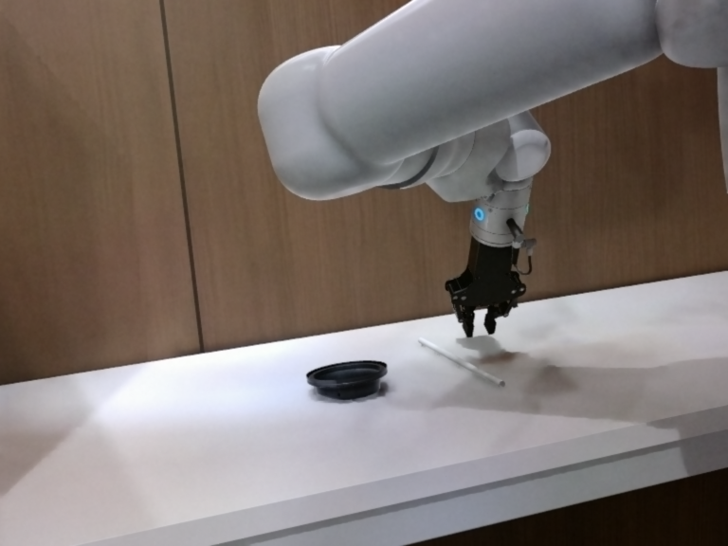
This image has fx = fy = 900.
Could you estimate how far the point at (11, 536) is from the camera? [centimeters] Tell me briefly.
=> Depth: 69.1 cm.
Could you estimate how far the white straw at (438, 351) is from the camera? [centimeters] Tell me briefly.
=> Depth: 109.9 cm.
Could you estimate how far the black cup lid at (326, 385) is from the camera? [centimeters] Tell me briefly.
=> Depth: 94.4 cm.
